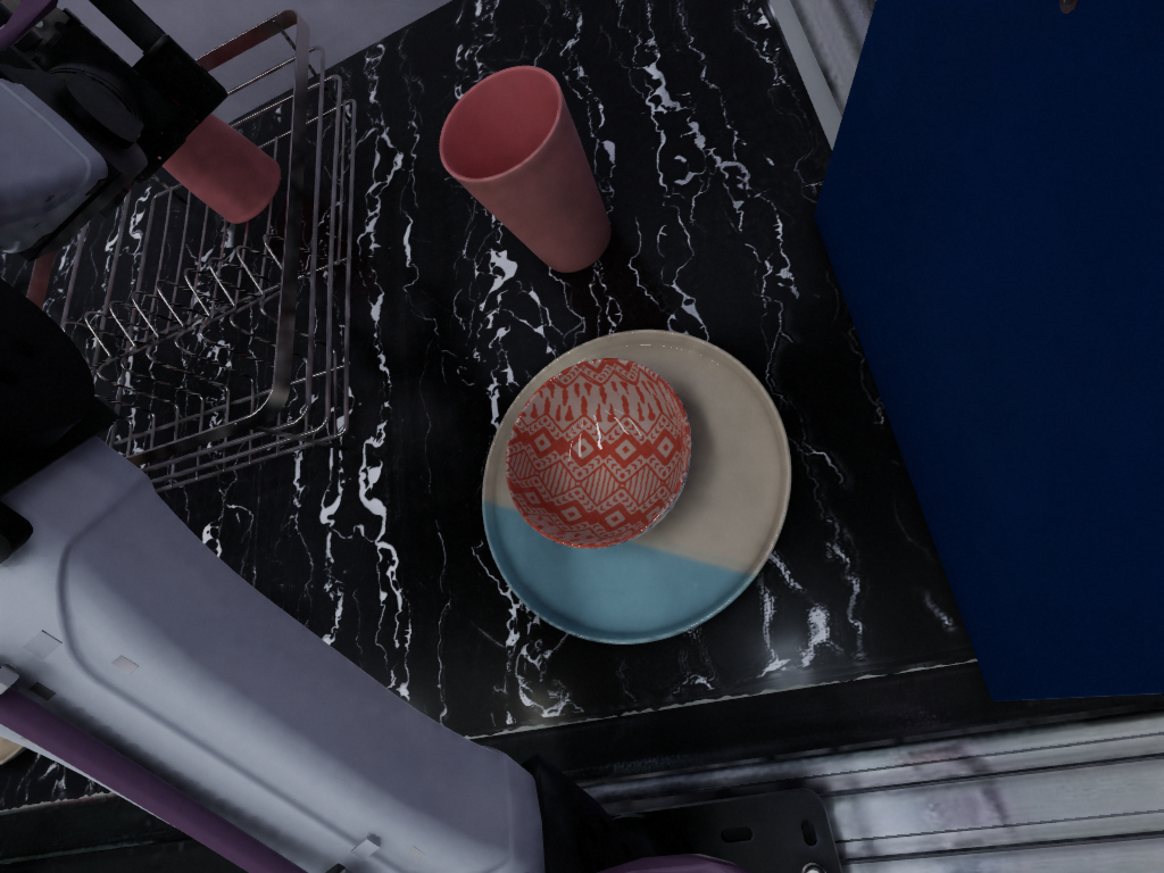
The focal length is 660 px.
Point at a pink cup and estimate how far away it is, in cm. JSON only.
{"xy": [541, 163], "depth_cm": 39.9}
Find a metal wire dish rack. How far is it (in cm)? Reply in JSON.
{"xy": [221, 53], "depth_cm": 61.1}
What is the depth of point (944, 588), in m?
0.353
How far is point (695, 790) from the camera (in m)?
0.365
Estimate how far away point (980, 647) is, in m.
0.326
